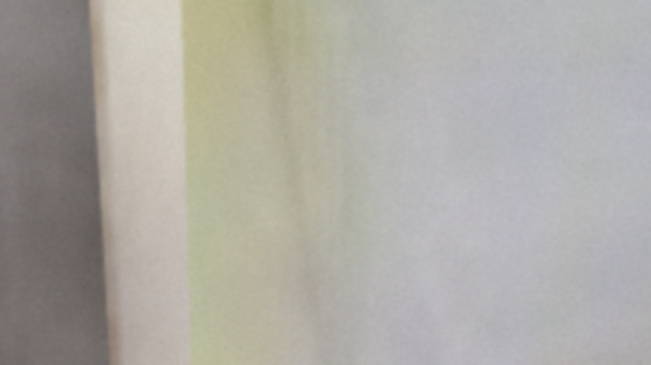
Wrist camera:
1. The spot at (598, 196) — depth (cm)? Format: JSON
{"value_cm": 3.8}
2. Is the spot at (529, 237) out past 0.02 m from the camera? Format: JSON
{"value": true}
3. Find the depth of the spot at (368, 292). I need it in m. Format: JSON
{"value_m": 0.037}
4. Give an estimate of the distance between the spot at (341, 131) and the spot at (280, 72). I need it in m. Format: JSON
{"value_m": 0.002}
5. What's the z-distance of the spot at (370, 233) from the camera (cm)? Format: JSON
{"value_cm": 3.6}
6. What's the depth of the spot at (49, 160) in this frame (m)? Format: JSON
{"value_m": 0.083}
